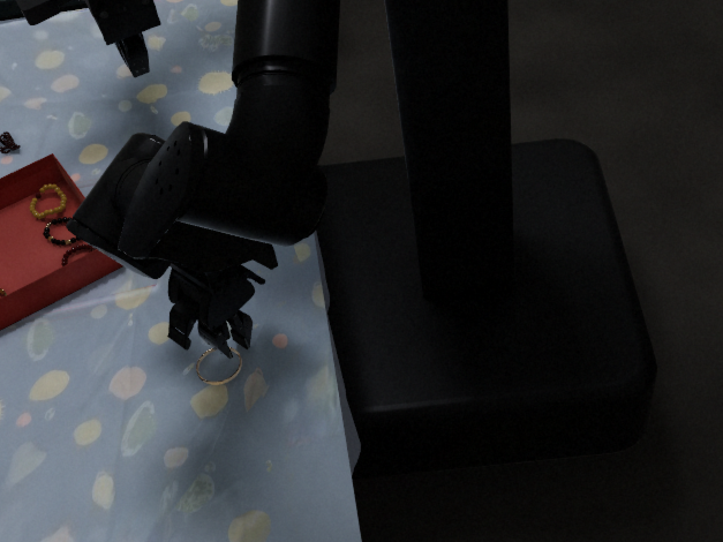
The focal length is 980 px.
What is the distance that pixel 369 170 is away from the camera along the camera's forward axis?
69.06 inches

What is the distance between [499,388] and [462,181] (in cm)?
30.4

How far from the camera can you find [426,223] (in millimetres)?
1400

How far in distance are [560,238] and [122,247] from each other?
36.54 inches

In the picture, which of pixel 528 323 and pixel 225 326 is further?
pixel 528 323

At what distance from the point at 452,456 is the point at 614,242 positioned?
1.421 ft

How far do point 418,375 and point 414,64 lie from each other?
47.2cm

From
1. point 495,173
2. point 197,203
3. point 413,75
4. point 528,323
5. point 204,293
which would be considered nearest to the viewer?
point 197,203

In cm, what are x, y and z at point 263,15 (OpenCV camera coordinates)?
(-7.7, -20.0, 77.4)

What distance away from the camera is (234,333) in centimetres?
125.5

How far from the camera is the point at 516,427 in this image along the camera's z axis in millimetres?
1417

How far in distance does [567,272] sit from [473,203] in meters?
0.250

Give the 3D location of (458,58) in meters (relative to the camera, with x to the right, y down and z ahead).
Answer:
(0.118, -0.260, 1.193)

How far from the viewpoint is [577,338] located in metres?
1.441

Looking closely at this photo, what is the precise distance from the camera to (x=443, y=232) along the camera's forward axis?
1414mm

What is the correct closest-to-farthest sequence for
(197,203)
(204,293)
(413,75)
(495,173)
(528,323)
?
(197,203) → (204,293) → (413,75) → (495,173) → (528,323)

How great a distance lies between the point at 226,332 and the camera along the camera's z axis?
1.207 meters

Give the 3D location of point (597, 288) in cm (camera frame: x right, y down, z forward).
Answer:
(36.7, 2.8, 150.0)

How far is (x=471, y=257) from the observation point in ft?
4.775

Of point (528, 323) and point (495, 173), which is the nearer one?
point (495, 173)

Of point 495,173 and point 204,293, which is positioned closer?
point 204,293

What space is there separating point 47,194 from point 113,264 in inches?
8.69

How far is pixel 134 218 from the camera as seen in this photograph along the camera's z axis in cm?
80.4
